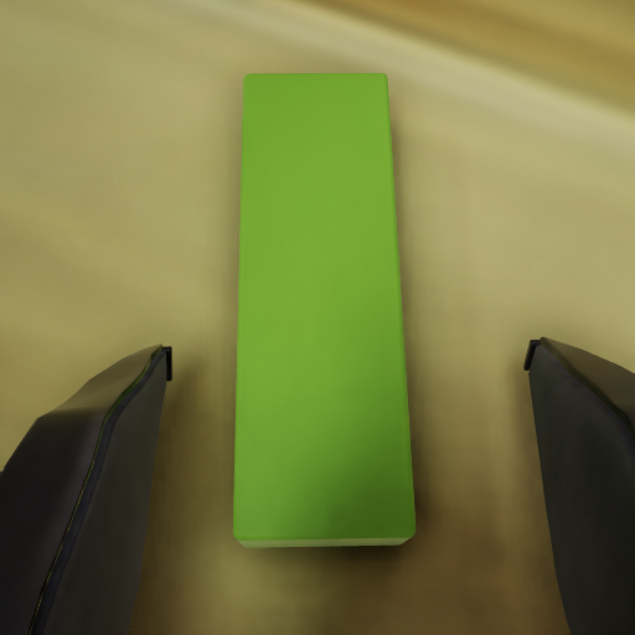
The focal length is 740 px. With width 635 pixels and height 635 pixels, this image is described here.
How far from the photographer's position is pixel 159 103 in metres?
0.14

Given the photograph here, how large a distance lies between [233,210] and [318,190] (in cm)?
2.1

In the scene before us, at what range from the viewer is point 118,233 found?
0.13 meters

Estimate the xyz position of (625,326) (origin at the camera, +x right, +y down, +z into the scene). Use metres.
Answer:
(0.050, 0.002, 0.120)

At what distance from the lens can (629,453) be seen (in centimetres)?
6.8

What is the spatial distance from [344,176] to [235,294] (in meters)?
0.03

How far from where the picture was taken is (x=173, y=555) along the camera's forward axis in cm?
10.7

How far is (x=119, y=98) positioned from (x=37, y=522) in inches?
3.73

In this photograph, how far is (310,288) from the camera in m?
0.11

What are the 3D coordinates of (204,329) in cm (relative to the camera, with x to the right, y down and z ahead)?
(-1.8, 0.2, 12.0)

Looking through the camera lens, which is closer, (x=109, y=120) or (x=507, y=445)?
(x=507, y=445)

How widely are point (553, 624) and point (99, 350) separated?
0.08 meters

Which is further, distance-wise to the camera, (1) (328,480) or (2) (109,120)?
(2) (109,120)

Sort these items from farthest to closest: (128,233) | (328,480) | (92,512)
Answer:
(128,233) → (328,480) → (92,512)

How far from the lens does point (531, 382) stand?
0.324ft

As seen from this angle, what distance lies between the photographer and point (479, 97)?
0.14 meters

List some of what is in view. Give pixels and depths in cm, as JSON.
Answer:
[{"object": "green block", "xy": [308, 413], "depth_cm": 10.0}]

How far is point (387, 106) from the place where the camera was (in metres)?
0.12
